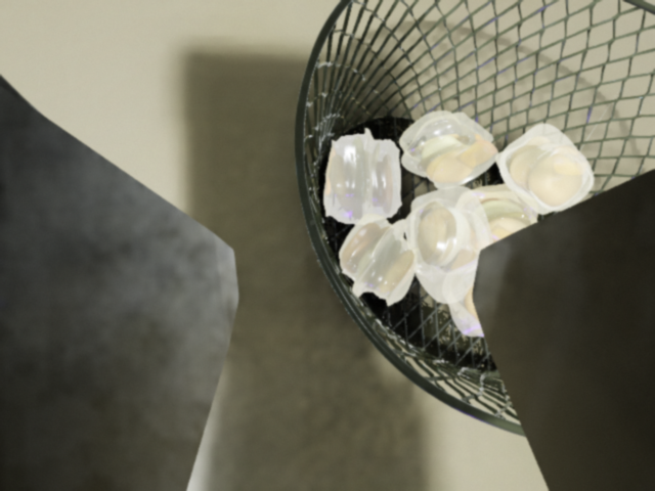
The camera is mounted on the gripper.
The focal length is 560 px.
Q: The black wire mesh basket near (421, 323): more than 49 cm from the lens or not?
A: No
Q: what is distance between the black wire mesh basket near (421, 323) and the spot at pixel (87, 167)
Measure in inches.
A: They're about 9.5 in apart.
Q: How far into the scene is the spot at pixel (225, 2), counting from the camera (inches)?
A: About 11.3 in.
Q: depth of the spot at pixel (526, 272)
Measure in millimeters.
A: Close to 81 mm.
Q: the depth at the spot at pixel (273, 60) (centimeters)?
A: Around 28.7 cm.
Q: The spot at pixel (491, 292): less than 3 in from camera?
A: No
